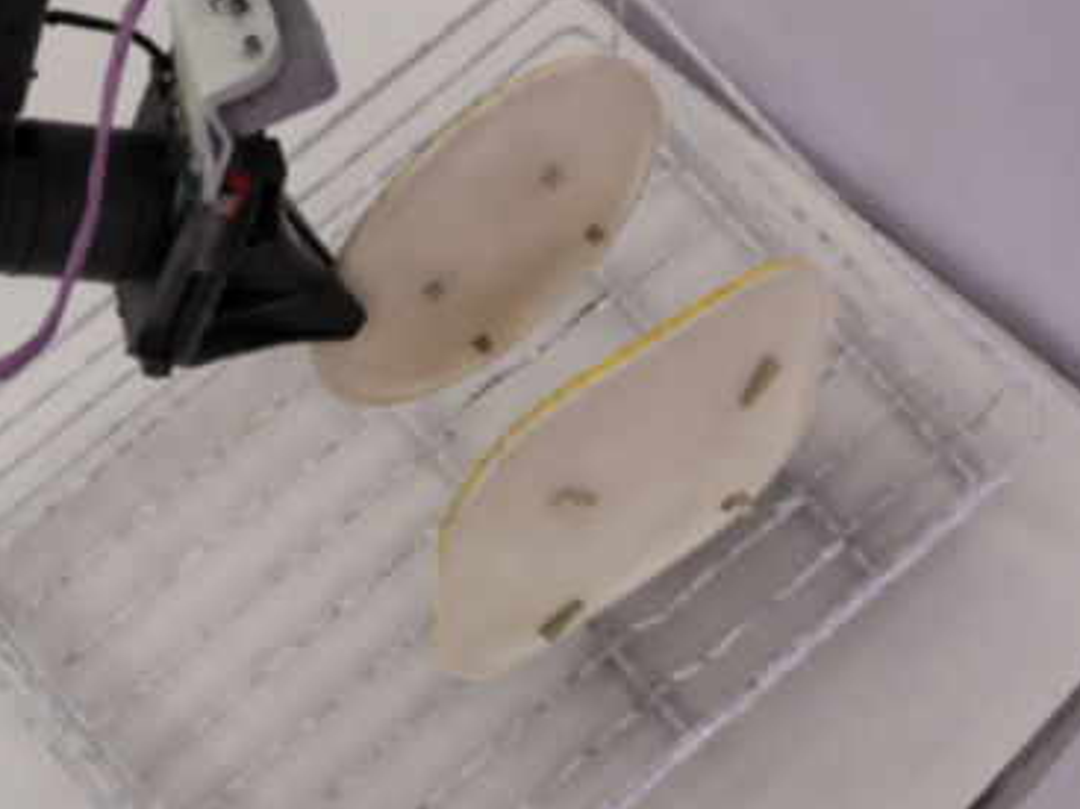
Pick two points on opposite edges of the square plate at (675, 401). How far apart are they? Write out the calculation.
Physical size: about 20.1 cm
Opposite edges: (435, 596), (826, 336)
Apparent size = sqrt((826 - 435)^2 + (596 - 336)^2) = 470 px
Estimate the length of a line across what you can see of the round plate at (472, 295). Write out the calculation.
Physical size: about 17.9 cm
Opposite edges: (325, 391), (644, 72)
Apparent size = sqrt((644 - 325)^2 + (391 - 72)^2) = 451 px
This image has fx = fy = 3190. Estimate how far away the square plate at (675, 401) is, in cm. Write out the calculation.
Distance from the camera = focal length * physical size / apparent size = 3190 * 20.1 / 470 = 136.4 cm
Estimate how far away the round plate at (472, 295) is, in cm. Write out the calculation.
Distance from the camera = focal length * physical size / apparent size = 3190 * 17.9 / 451 = 126.6 cm
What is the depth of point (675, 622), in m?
1.42
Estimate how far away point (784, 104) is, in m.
1.48
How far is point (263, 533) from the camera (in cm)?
143.9
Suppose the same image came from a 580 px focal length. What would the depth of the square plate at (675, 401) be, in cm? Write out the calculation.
Distance from the camera = focal length * physical size / apparent size = 580 * 20.1 / 470 = 24.8 cm
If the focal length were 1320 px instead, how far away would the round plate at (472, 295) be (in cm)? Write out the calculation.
Distance from the camera = focal length * physical size / apparent size = 1320 * 17.9 / 451 = 52.4 cm
